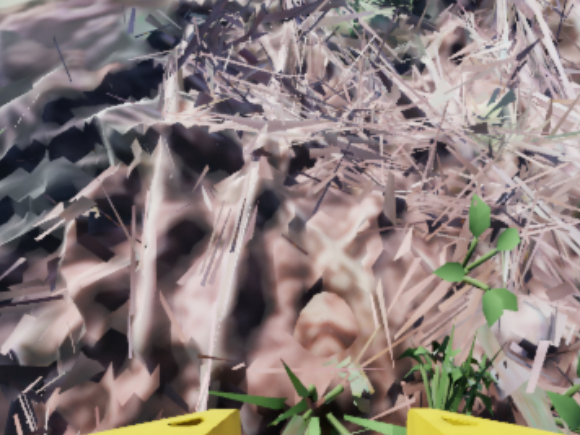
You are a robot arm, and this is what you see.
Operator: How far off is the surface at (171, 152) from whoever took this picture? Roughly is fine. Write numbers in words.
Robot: thirteen centimetres
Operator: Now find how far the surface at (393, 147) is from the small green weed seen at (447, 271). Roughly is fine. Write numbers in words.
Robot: eight centimetres
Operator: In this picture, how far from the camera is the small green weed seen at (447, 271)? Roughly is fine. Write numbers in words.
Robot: nine centimetres
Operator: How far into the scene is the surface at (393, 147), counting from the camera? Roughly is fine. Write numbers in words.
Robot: fifteen centimetres
